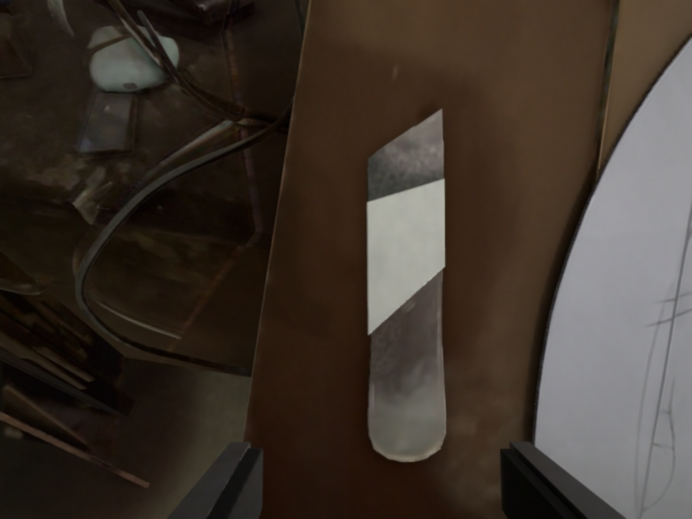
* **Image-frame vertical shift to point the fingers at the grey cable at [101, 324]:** up
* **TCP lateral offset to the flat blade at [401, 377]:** 0.015 m right
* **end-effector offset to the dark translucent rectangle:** 0.140 m left, 0.116 m up and 0.112 m forward
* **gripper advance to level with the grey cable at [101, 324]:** 0.142 m
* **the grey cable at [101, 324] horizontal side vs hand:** left
